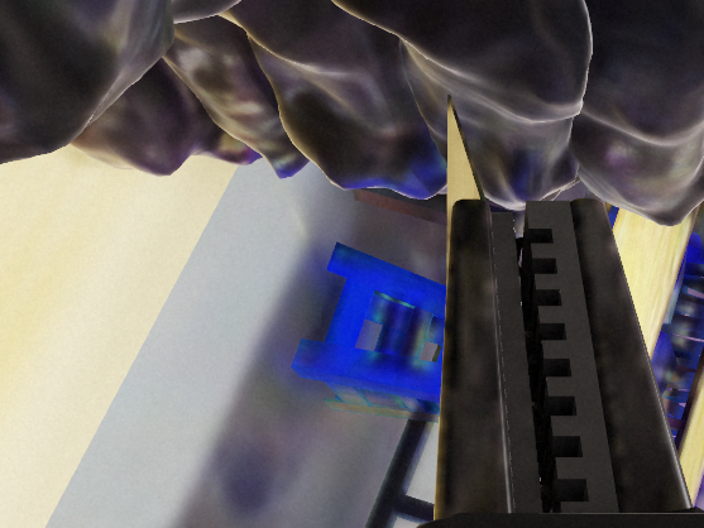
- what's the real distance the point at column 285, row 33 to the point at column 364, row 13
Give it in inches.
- Around 3.2in.
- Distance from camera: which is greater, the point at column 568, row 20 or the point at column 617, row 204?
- I think the point at column 617, row 204.
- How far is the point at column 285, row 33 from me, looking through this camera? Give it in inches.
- It's about 30.4in away.
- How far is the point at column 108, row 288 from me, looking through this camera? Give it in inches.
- 45.1in from the camera.
